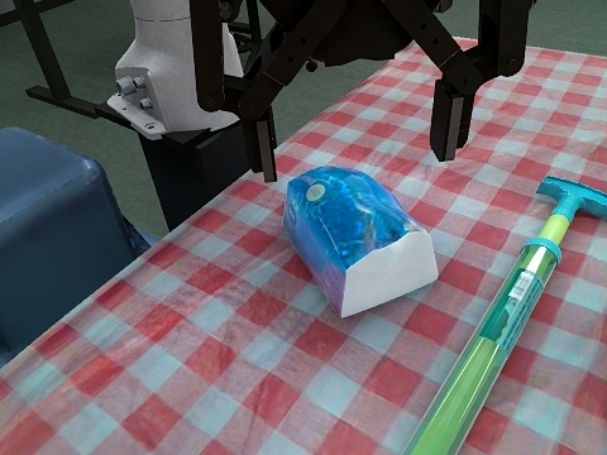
Estimate depth: the blue plastic pack near (343, 214).
40.8 cm.

Camera-to-green toy water pump near (488, 358) range?
34.0 cm.

Where along the depth axis is the spot at pixel (266, 41), counting from the camera?
23.6 cm.

What's the range from the camera to the spot at pixel (459, 138)?
25.9 cm.

hey which is further back, the spot at pixel (323, 202) or the spot at pixel (440, 128)
The spot at pixel (323, 202).

Depth reading at the spot at pixel (12, 348)?
57.3 cm.

